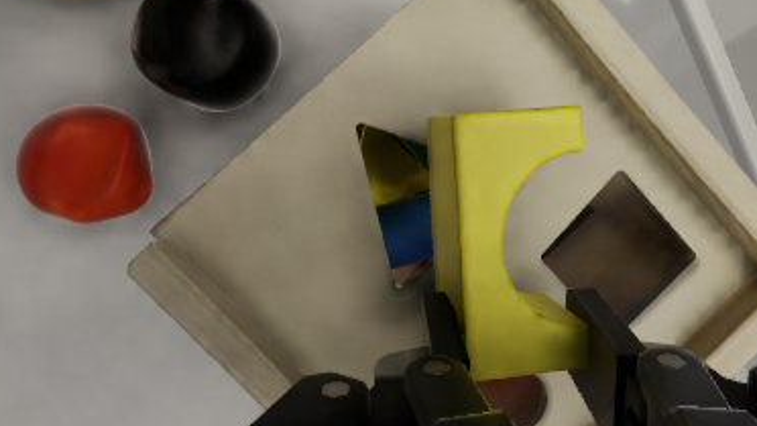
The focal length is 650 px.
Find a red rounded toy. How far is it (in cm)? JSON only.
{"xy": [90, 184], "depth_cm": 25.9}
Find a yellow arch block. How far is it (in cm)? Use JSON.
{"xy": [464, 257], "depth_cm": 14.3}
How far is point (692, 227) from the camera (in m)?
0.19
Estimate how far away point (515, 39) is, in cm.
18.3
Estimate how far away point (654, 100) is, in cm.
17.4
